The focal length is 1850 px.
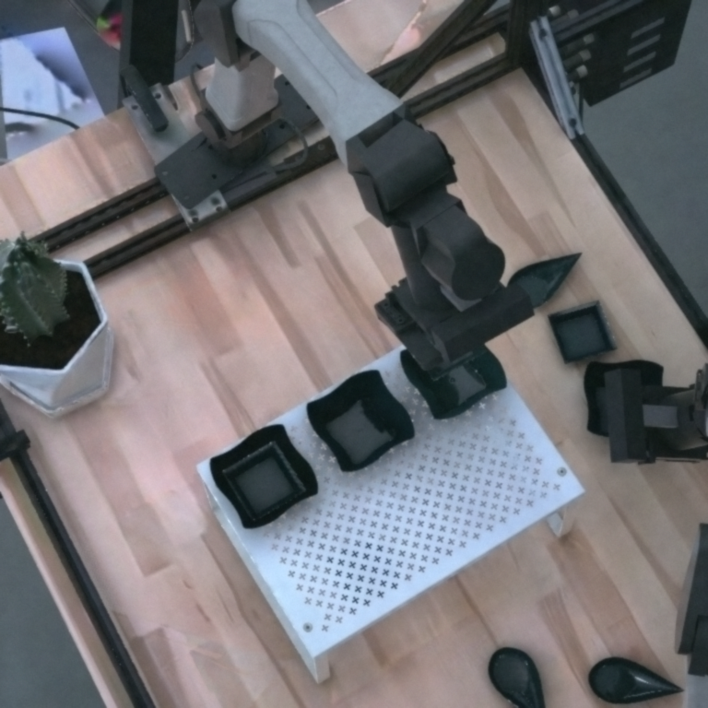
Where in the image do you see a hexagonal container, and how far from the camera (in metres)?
(51, 414), 2.021 metres

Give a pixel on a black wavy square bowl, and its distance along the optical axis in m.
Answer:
(368,434), 1.869 m

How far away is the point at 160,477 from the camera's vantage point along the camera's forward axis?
2.021 meters

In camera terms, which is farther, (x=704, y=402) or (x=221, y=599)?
(x=221, y=599)

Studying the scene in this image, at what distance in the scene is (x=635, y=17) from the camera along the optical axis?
7.267 feet

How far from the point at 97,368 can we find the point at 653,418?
0.601m

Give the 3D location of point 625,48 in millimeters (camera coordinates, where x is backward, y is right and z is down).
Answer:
(-2253, 331, -372)

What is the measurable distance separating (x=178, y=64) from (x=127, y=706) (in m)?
1.390

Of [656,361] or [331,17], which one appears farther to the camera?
[331,17]

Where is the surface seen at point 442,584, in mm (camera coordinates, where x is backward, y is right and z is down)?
(-1972, 95, 245)

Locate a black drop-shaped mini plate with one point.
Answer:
(547,282)

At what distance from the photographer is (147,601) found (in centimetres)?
197.2

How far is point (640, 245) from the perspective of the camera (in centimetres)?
211.0

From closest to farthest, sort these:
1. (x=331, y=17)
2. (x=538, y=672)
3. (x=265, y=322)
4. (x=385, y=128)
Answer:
(x=385, y=128) → (x=538, y=672) → (x=265, y=322) → (x=331, y=17)

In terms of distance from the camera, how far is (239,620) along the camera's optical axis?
196.2 centimetres

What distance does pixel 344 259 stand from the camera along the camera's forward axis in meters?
2.109

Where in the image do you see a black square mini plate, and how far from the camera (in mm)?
[584, 331], 2068 mm

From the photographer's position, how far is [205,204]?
2108 mm

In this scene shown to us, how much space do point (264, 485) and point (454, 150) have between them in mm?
522

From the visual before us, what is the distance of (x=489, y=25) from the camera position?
219.3 cm

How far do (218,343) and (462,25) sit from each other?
17.46 inches

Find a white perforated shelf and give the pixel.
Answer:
[295, 616]
